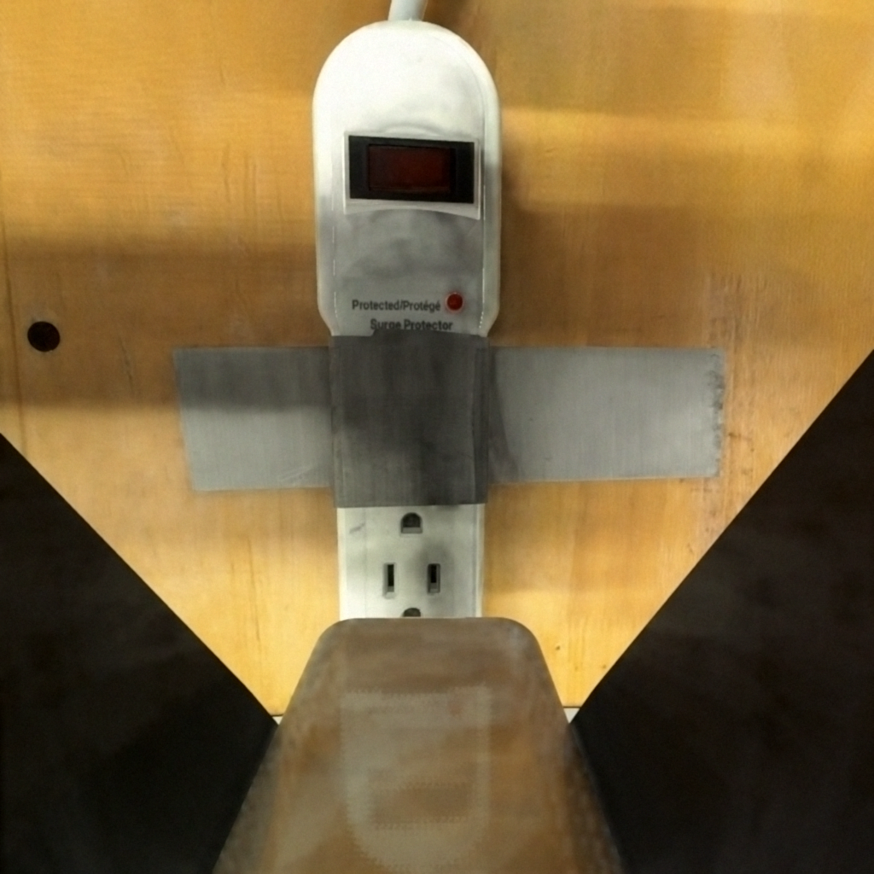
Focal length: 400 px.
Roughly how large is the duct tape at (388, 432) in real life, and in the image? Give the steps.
True size ≈ 18.9 cm
Edges: (181, 423), (722, 407)
Size in the image = √((722 − 181)² + (423 − 407)²) = 541 px
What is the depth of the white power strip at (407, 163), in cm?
10.0
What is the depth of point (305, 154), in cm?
12.7
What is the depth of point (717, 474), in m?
0.146
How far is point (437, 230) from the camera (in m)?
0.102
